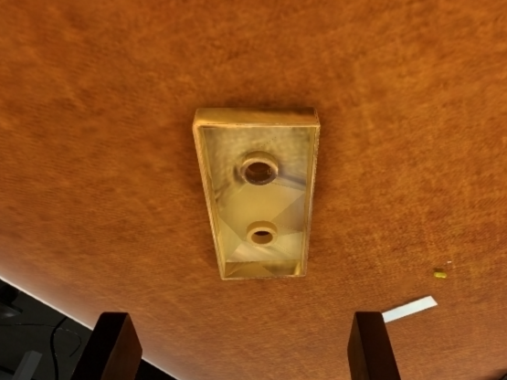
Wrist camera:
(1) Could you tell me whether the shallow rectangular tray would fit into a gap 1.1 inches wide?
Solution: No
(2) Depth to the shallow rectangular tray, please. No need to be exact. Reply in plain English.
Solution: Along the camera's viewing axis, the shallow rectangular tray is 5 inches out.
